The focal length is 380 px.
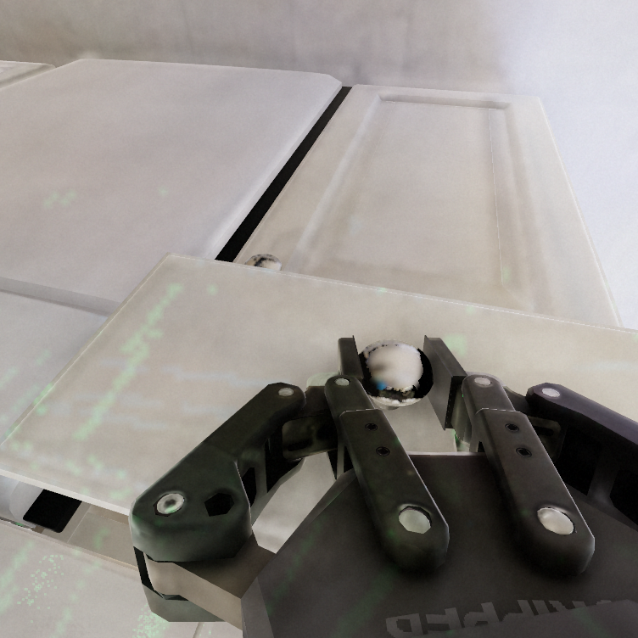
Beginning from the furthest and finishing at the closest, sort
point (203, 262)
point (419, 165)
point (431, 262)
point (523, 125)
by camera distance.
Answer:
point (523, 125), point (419, 165), point (431, 262), point (203, 262)

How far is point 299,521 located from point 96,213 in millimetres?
356

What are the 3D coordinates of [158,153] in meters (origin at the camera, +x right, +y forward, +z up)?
(-0.193, 0.456, 0.199)

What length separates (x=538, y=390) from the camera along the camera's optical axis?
11.6 cm

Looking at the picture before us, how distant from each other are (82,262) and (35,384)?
12.7 cm

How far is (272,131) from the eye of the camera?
508mm

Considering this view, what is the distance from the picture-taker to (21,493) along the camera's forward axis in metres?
0.199

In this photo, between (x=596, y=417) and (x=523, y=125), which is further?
(x=523, y=125)

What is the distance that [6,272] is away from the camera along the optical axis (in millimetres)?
304

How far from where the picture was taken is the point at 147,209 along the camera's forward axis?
370 mm

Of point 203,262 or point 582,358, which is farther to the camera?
point 203,262

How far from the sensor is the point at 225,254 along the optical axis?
0.360 meters

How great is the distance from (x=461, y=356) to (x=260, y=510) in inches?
4.72

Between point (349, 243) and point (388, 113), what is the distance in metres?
0.355

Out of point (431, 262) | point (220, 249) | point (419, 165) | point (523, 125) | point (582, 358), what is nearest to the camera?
point (582, 358)

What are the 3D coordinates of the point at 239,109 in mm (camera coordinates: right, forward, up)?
(-117, 560, 308)

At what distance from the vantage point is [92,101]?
59.0cm

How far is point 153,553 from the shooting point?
73 millimetres

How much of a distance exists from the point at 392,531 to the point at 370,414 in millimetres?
34

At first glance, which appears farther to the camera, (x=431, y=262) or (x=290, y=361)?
(x=431, y=262)

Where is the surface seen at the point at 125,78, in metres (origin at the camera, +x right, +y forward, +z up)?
(-0.345, 0.675, 0.428)

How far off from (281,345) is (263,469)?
9.0 cm

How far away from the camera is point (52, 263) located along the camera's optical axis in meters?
0.312
